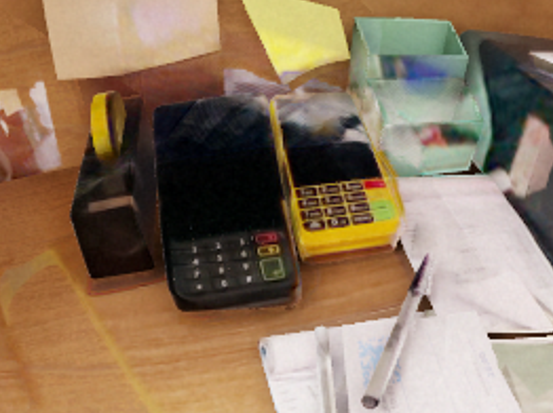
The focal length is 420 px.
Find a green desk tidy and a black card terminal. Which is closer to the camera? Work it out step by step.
Green desk tidy: pixel (404, 72), depth ≈ 31.6 cm
Black card terminal: pixel (229, 140), depth ≈ 27.6 cm
Comparison: 27.6 < 31.6
Closer: black card terminal
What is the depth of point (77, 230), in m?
0.218
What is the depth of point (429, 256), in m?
0.254
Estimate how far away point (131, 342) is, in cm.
22.0
